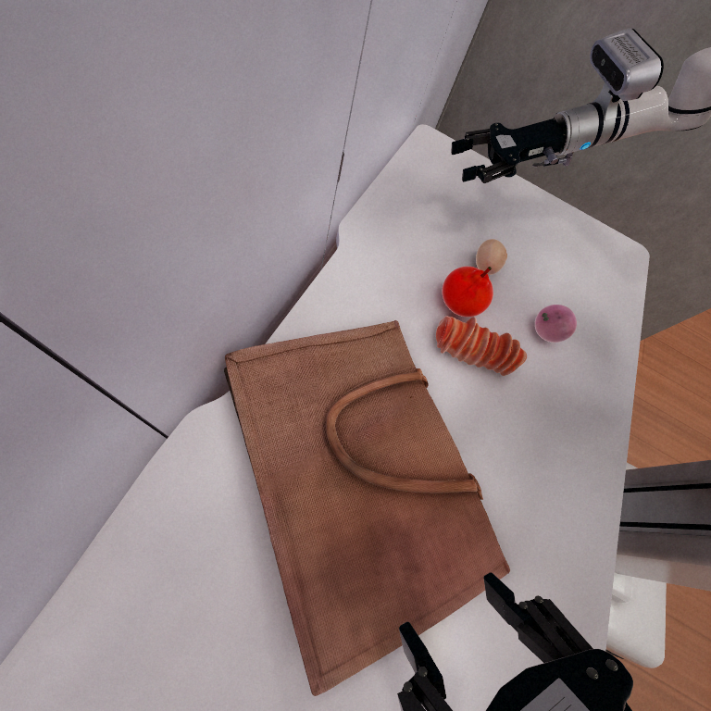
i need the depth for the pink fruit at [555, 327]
55.7 cm
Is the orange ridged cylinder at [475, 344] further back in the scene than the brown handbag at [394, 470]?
yes
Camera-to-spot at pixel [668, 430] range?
152.7 cm
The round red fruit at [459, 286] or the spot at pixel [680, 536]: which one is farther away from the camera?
the spot at pixel [680, 536]
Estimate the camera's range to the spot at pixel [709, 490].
62.8 cm
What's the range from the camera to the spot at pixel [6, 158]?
13.4 cm
